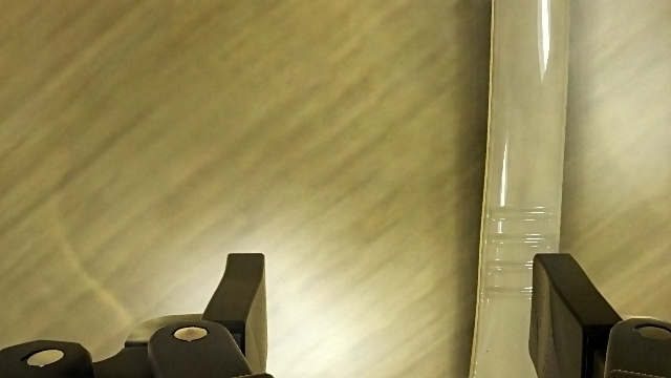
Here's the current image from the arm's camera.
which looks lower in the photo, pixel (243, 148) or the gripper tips the gripper tips
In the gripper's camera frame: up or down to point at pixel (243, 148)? up
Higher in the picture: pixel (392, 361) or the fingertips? the fingertips
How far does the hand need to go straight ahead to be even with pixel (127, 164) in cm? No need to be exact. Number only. 8
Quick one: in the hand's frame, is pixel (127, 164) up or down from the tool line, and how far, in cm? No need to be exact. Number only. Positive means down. -1
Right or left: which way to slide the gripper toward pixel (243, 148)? left
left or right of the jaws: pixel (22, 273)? left
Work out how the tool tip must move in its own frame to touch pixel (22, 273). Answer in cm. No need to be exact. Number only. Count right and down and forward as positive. [-11, 2, 8]
